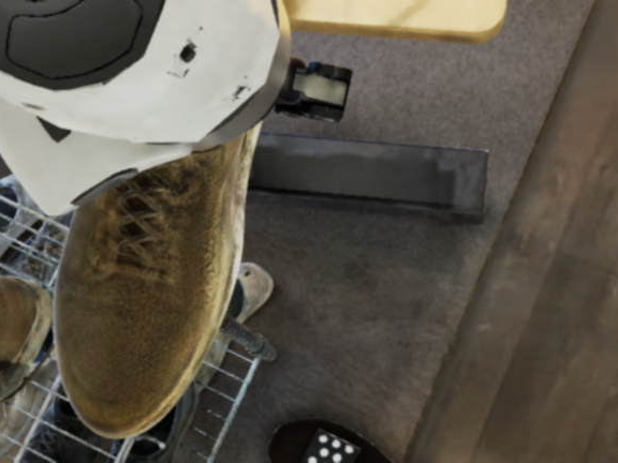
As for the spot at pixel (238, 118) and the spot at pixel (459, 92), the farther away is the spot at pixel (459, 92).
